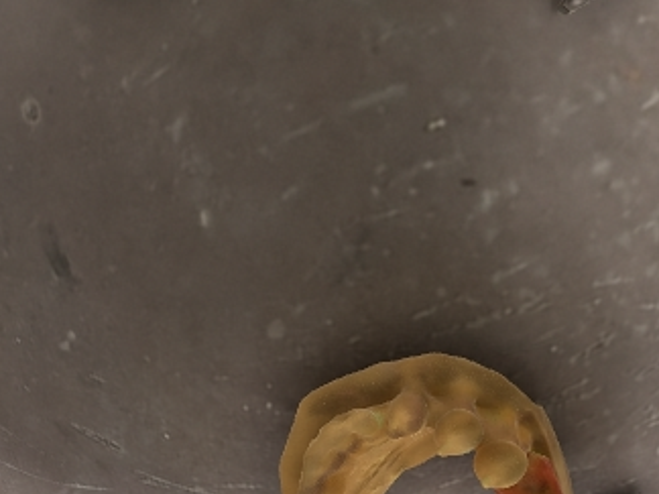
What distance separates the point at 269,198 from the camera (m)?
0.096 m.
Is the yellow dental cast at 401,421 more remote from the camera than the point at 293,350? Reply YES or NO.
NO.
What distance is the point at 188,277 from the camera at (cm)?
10.2 cm.
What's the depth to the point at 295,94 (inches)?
3.6 in.
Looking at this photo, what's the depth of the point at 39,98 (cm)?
9.7 cm.
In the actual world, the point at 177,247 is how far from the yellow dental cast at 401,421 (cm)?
4.9 cm.
